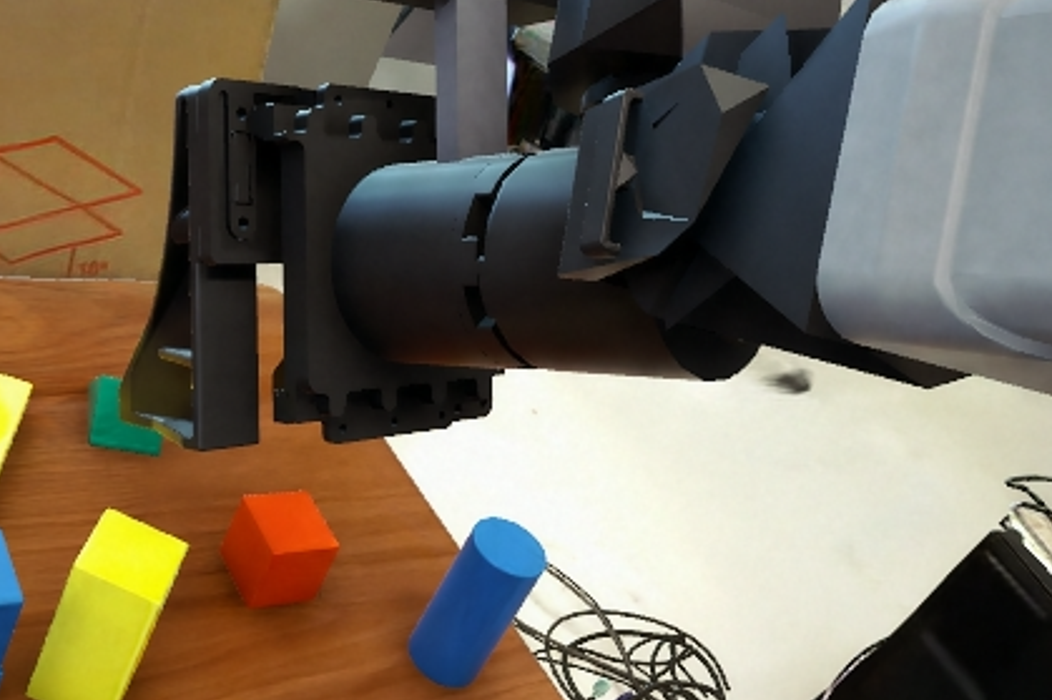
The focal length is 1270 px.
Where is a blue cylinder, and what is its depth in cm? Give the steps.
Location: (483, 565)
Endpoints: (430, 679), (522, 526)
Size in the image = sqrt((522 - 430)**2 + (679 - 526)**2) = 179 px
True size ~ 6.7 cm
Depth = focal length * true size / size in the image = 1270 * 6.7 / 179 = 47.5 cm
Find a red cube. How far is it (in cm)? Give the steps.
Location: (269, 528)
Endpoints: (252, 494), (306, 602)
Size in the image = sqrt((306 - 252)**2 + (602 - 494)**2) = 121 px
True size ~ 4.7 cm
Depth = focal length * true size / size in the image = 1270 * 4.7 / 121 = 49.3 cm
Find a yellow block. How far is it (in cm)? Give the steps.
Location: (121, 553)
Endpoints: (60, 599), (149, 637)
Size in the image = sqrt((149 - 60)**2 + (637 - 599)**2) = 97 px
True size ~ 2.9 cm
Depth = focal length * true size / size in the image = 1270 * 2.9 / 97 = 38.0 cm
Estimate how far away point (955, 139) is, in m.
0.176
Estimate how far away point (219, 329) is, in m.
0.349
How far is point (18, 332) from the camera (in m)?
0.550
